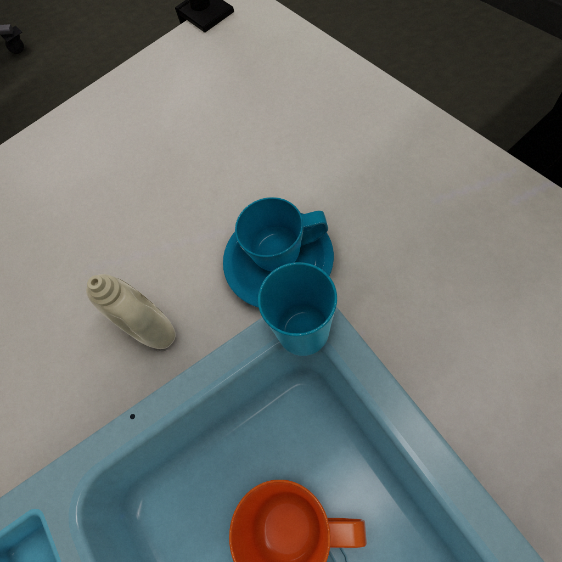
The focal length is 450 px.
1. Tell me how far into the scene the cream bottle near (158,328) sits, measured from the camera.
It's 35.2 cm away.
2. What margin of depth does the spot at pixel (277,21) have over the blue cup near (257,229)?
I'd say 13.7 cm.
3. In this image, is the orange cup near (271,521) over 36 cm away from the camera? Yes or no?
No.
